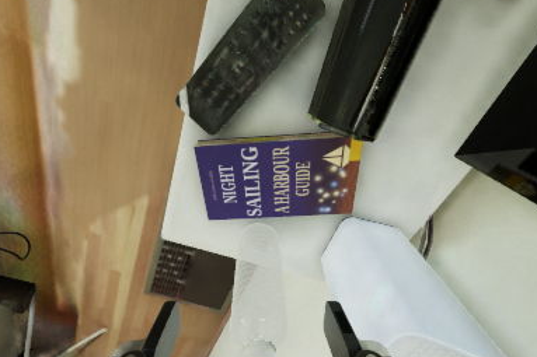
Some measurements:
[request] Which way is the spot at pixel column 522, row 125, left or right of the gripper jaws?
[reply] Confirmed: right.
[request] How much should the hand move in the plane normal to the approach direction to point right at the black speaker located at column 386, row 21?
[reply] The in-plane displacement from the gripper axis to the black speaker located at column 386, row 21 amounts to 0.100 m right and 0.180 m up.
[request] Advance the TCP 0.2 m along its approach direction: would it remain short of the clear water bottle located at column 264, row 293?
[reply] no
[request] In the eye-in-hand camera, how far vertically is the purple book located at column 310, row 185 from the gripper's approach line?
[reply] 0.036 m up in the tool frame.
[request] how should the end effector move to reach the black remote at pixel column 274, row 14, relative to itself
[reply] I'd say 0.019 m right, 0.200 m up and 0.136 m forward.
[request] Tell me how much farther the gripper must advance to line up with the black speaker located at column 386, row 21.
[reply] Around 0.089 m forward.
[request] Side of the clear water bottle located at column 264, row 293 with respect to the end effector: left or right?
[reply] Should be right.
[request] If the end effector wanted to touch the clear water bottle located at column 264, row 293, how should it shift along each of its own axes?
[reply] The TCP reaches the clear water bottle located at column 264, row 293 after a tool-frame translation of 0.012 m right, 0.057 m down and 0.085 m forward.
